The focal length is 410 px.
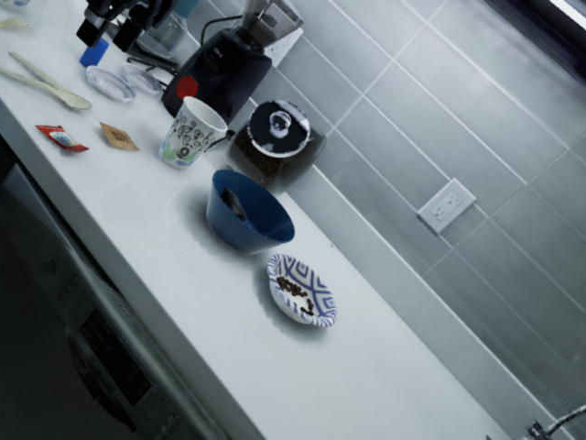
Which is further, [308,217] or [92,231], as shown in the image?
[308,217]

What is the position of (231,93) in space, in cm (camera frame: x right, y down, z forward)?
(-13.6, -28.0, 92.1)

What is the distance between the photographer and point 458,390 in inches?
35.10

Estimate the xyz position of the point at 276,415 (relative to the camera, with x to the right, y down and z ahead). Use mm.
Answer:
(-20, 233, 492)

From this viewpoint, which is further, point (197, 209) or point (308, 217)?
point (308, 217)

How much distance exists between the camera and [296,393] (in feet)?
1.780

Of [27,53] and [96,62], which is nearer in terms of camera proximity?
[27,53]

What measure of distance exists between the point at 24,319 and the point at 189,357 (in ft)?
0.914

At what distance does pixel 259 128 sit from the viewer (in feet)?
2.747

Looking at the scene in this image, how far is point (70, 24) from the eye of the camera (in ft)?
3.022

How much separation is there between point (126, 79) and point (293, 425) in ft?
2.529

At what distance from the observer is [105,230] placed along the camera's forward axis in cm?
53.0

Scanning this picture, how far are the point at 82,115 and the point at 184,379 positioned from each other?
46.1 centimetres

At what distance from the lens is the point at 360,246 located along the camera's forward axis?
99.6 cm

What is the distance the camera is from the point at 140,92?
908 millimetres

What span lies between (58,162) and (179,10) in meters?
0.654

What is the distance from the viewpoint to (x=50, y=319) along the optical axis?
572 mm
